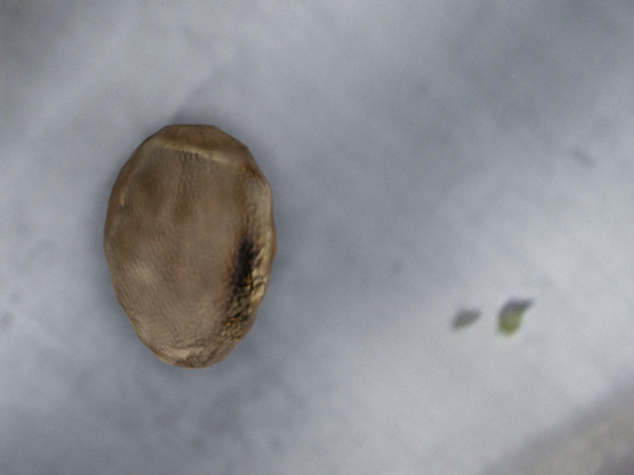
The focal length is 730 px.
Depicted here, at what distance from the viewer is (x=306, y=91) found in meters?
0.175

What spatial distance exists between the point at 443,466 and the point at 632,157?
101 millimetres

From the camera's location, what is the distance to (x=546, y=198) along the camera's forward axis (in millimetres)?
190

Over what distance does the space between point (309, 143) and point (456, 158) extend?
0.123 ft

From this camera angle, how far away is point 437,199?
0.187 m

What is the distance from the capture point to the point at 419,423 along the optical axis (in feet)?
0.676

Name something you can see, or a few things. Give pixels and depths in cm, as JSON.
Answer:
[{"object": "small root vegetable", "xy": [187, 309], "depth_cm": 14.9}]

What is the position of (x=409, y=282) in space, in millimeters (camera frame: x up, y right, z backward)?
(-12, 25, -193)

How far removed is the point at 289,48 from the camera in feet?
0.563

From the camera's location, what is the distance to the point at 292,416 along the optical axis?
201 mm

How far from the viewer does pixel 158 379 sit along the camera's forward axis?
0.193 meters

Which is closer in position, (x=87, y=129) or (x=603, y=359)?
(x=87, y=129)

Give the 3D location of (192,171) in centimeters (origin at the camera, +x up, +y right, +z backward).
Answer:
(1.3, -2.5, -14.6)

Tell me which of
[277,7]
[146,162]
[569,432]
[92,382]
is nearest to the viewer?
[146,162]

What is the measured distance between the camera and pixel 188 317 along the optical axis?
5.91 inches

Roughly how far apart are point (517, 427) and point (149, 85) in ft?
0.456

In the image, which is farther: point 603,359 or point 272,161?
point 603,359

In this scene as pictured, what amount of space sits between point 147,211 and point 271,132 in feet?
0.144
